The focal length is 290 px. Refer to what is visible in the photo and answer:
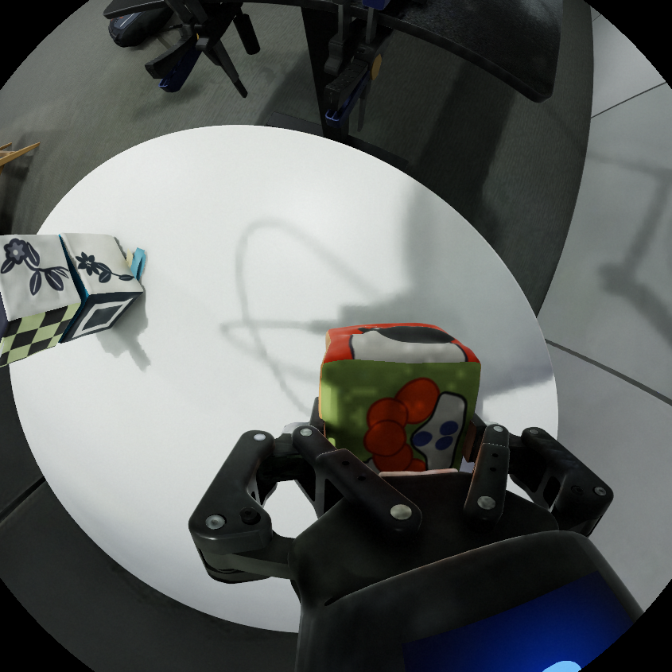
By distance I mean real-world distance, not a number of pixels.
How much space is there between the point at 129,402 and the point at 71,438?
0.212 m

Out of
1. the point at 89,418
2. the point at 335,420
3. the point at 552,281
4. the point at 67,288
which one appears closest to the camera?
the point at 335,420

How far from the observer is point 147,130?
2.707 ft

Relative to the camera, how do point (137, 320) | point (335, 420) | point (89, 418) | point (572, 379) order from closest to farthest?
1. point (335, 420)
2. point (137, 320)
3. point (89, 418)
4. point (572, 379)

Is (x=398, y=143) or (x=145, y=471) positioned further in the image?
(x=398, y=143)

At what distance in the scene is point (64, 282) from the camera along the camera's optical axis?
14.9 centimetres

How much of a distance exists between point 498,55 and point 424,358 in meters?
0.292

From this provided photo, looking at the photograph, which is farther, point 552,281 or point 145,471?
point 552,281

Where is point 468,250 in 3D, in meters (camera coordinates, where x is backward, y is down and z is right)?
(-0.231, -0.076, 0.119)

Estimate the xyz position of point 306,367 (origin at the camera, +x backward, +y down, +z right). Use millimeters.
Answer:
(-261, 29, -27)

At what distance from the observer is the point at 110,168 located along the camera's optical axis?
21.6 cm

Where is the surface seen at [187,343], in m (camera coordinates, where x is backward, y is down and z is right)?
(-0.261, 0.008, -0.149)

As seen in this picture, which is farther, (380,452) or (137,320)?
(137,320)

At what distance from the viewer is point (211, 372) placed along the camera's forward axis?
0.875 feet

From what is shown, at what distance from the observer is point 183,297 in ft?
0.819

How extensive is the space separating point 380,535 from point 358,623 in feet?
0.120

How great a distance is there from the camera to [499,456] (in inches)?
3.34

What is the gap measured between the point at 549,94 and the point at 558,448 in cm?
30.3

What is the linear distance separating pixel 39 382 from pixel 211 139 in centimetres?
46.9

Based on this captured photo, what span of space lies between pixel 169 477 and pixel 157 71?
1.679 feet

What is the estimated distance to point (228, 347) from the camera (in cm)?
26.0

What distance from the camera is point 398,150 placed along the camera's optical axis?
0.848 m

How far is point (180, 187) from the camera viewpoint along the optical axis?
8.81 inches
